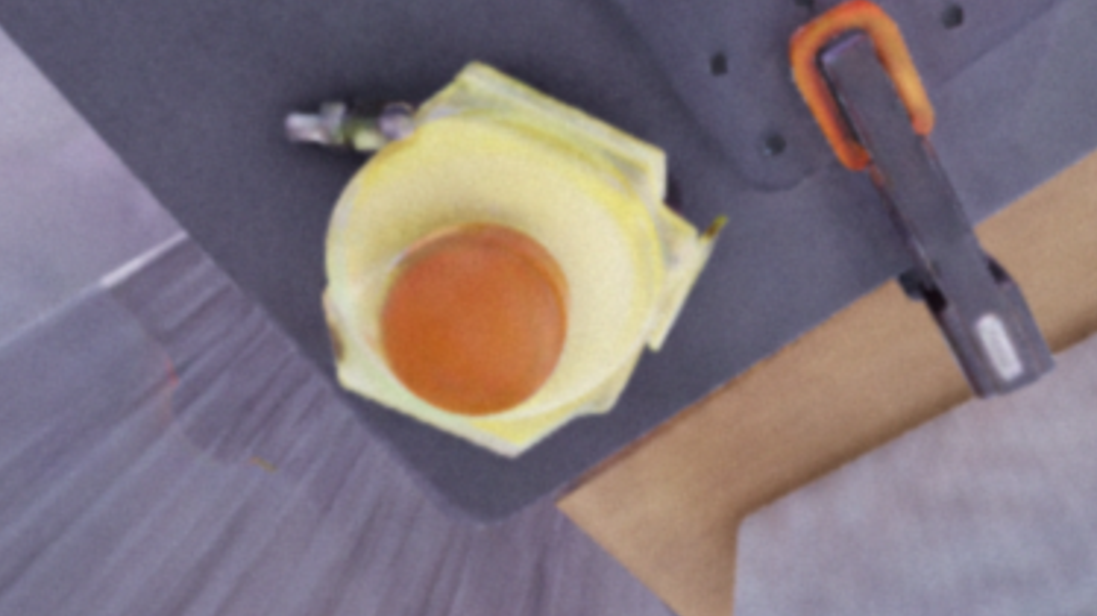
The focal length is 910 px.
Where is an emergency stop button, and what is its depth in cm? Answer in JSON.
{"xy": [447, 253], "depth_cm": 17.8}
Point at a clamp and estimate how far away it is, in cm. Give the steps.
Location: (872, 89)
Endpoints: (824, 12), (1013, 390)
Span in the image = sqrt((1013 - 824)^2 + (390 - 12)^2) = 423 px
Physical span ≈ 10.3 cm
Depth = focal length * physical span / span in the image = 910 * 10.3 / 423 = 22.2 cm
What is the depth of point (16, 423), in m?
0.423
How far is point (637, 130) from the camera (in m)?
0.251
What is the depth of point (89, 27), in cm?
25.4
